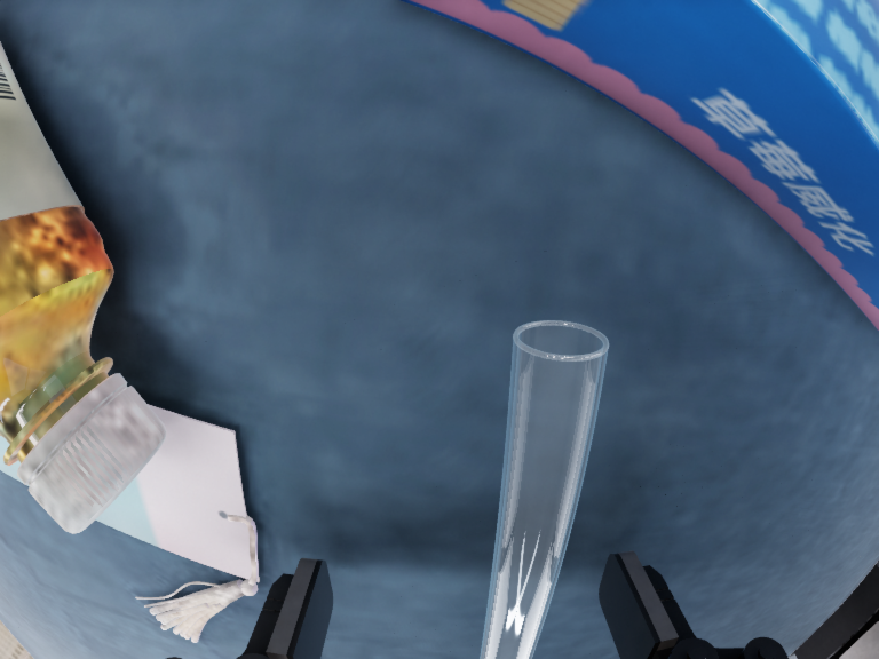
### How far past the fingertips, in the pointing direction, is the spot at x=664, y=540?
0.007 m

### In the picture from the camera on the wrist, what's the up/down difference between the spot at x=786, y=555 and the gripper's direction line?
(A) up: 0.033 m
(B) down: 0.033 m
B

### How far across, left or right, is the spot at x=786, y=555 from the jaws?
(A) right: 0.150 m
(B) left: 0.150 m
A

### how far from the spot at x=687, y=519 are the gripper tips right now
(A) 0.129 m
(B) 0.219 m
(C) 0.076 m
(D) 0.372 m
C

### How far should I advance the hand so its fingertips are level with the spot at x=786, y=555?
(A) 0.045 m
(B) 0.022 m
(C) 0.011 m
C

